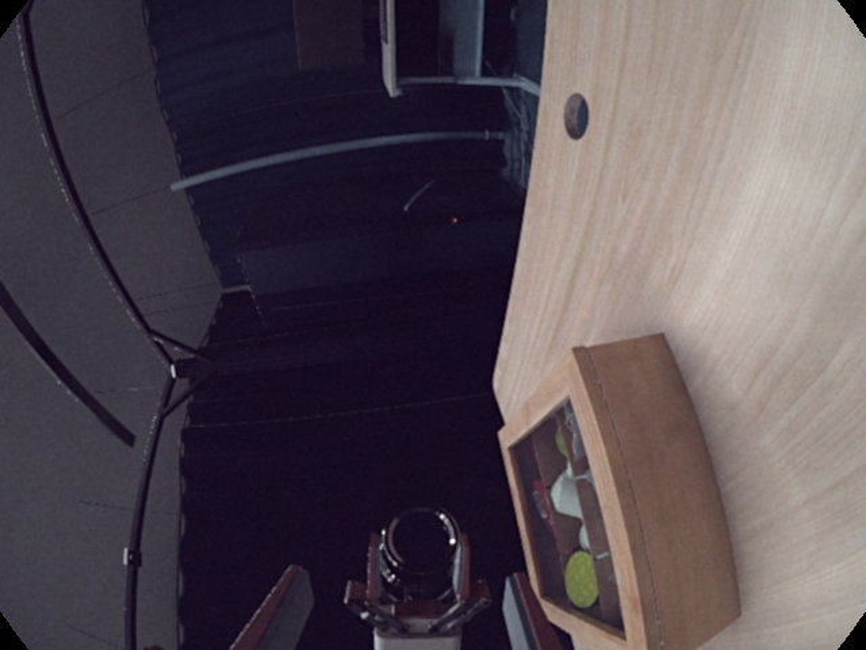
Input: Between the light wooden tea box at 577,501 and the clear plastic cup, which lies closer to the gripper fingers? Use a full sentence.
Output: The hand is nearer to either the light wooden tea box or the clear plastic cup, and that one is the clear plastic cup.
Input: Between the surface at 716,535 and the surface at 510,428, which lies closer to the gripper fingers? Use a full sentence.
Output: The hand is nearer to either the surface at 716,535 or the surface at 510,428, and that one is the surface at 716,535.
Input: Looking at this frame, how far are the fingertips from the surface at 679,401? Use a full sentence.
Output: The distance from the fingertips to the surface at 679,401 is 0.204 metres.
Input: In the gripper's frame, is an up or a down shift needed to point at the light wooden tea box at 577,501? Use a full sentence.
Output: For pointing at the light wooden tea box at 577,501, the required vertical shift in the gripper's own frame is down.
